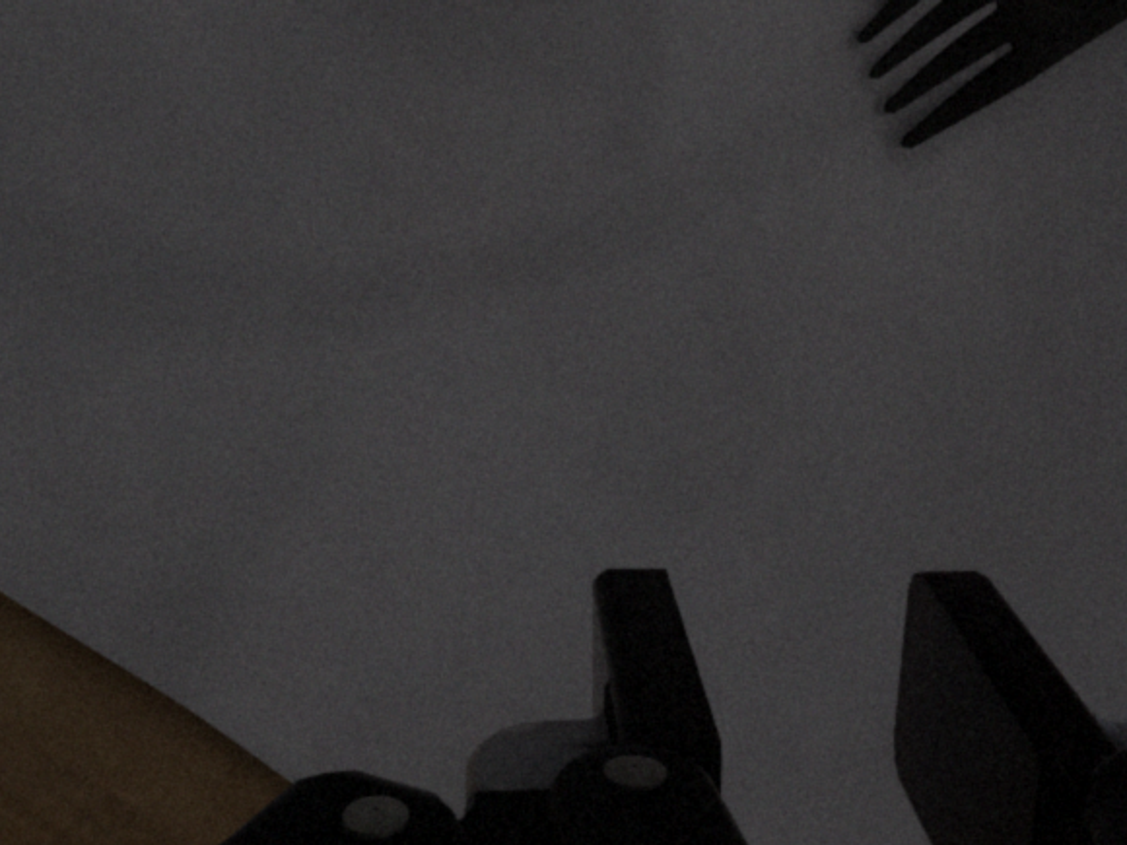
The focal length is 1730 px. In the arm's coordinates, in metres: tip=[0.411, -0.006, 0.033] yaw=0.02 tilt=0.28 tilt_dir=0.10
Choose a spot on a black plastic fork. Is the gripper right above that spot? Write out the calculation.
Black plastic fork: at (1038, 28)
Spot straight below the gripper: (487, 391)
Gap right in the image ~ 0.088 m
Gap up in the image ~ 0.049 m
Image right, in the arm's axes = (cos(yaw), sin(yaw)) = (cos(0.02), sin(0.02)) = (1.000, 0.020)
Image up, in the arm's axes = (-sin(yaw), cos(yaw)) = (-0.020, 1.000)
Move = gap right * image right + gap up * image up = 0.088 * (1.000, 0.020) + 0.049 * (-0.020, 1.000) = (0.087, 0.051) m
New position = tip + move = (0.411, -0.006) + (0.087, 0.051) = (0.498, 0.045) m
Length of the move = sqrt(0.087**2 + 0.051**2) = 0.101 m
Lined up (within 0.02 m)? 0.101 >= 0.02, so no
